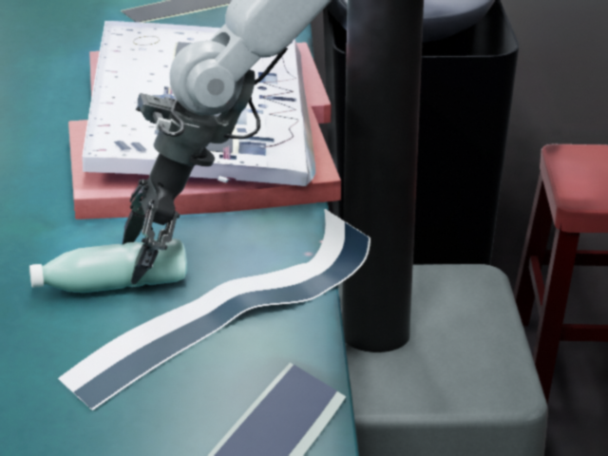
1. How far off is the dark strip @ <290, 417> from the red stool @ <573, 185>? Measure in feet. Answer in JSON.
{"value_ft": 4.7}
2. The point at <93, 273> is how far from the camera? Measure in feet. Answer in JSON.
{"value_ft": 6.8}
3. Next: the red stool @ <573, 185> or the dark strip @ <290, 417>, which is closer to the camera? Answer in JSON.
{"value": "dark strip"}
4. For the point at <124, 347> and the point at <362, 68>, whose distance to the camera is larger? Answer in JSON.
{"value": "point at <362, 68>"}
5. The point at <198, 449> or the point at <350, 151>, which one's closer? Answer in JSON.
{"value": "point at <198, 449>"}
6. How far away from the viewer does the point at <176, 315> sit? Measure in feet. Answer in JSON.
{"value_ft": 6.7}
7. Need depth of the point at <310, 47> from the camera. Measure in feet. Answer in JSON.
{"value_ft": 9.6}
